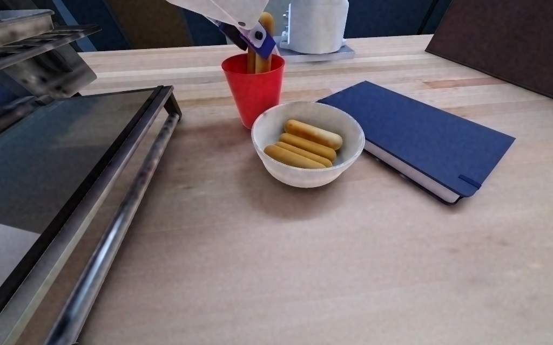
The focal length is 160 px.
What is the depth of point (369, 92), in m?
0.274
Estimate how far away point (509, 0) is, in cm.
31.6
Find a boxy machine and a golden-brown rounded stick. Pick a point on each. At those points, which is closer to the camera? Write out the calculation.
Boxy machine: pixel (56, 169), depth ≈ 14.2 cm
Golden-brown rounded stick: pixel (313, 135), depth ≈ 19.1 cm
Depths: 14.2 < 19.1
Answer: boxy machine
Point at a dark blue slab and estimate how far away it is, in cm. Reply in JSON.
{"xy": [426, 146], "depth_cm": 18.9}
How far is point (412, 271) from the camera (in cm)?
13.0
